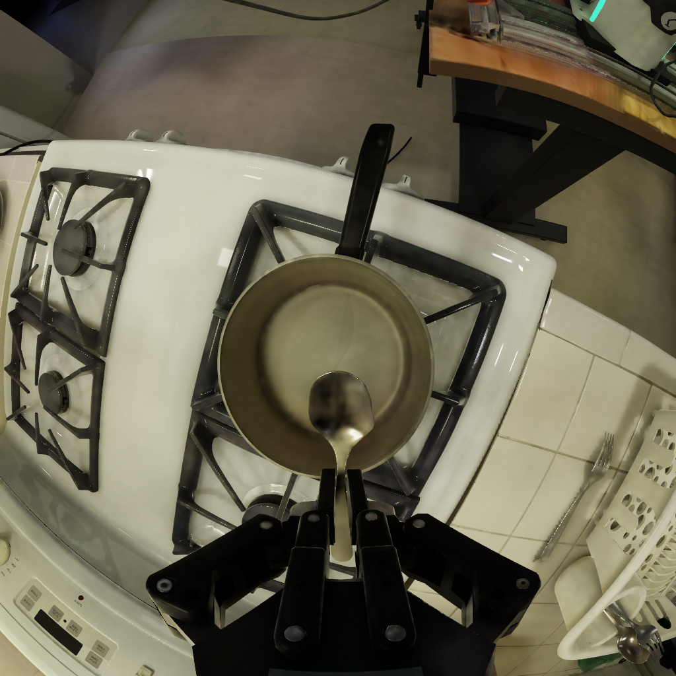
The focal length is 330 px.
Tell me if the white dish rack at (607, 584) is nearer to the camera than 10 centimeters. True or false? False
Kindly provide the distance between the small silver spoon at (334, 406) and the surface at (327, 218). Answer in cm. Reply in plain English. It's about 19.9 centimeters.
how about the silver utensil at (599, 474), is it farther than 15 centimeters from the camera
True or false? True
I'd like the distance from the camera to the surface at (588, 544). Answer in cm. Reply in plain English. Its depth is about 26.5 centimeters.
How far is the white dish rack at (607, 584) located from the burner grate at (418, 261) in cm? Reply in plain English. Around 40.7 centimeters.
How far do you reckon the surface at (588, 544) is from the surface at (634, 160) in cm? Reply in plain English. That's roughly 179.1 centimeters.
